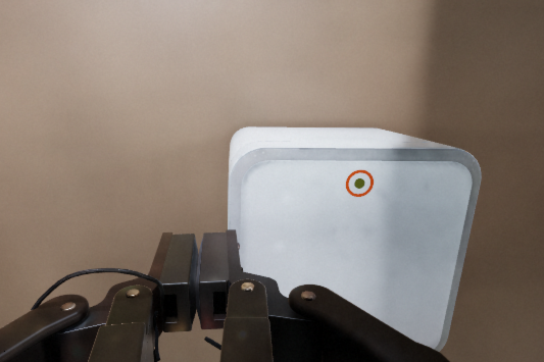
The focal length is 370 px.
Give me the in-plane correction for aiming the gripper at the spot at pixel (105, 17). -> left by 7.7 cm, up by 12.8 cm
Estimate the camera's range to the spot at pixel (105, 17). -> about 29.4 cm
Tell me the along-axis distance from the gripper's tips to the spot at pixel (344, 17). -> about 15.6 cm
How far forward along the tool axis does the spot at pixel (491, 265) sit relative to the gripper's fingertips? -> about 16.1 cm
how much sideways and how much vertical for the gripper to target the spot at pixel (491, 265) -> right by 27.9 cm, down by 9.5 cm
lateral offset of the spot at pixel (344, 17) from the gripper fingers? -> right by 11.2 cm
For the hand to aim right at the spot at pixel (344, 17), up or down according to its camera? -> up
